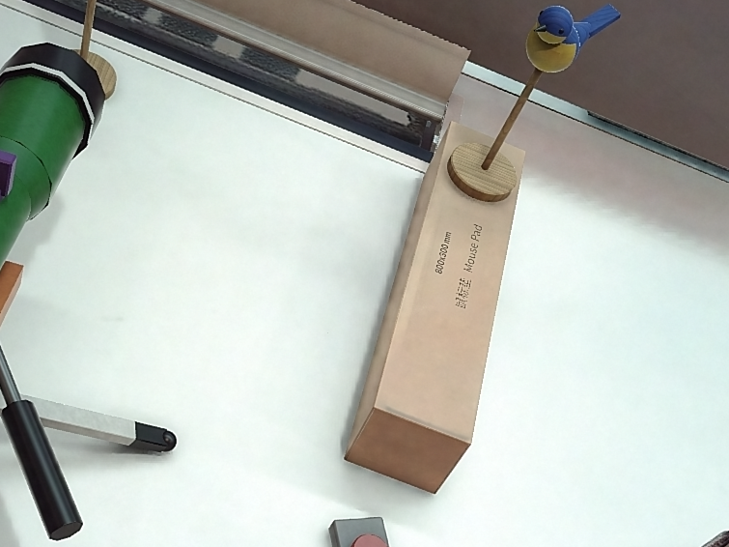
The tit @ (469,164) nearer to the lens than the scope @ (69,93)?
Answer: No.
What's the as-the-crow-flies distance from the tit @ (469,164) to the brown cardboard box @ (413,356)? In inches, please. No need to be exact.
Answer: 7 in.
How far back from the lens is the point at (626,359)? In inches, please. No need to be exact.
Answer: 33 in.
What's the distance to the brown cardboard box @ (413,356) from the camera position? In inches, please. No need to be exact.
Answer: 27 in.
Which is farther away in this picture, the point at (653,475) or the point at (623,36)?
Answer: The point at (623,36).
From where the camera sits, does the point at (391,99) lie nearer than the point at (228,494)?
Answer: No.
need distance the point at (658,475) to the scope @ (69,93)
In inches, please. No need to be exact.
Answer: 19 in.
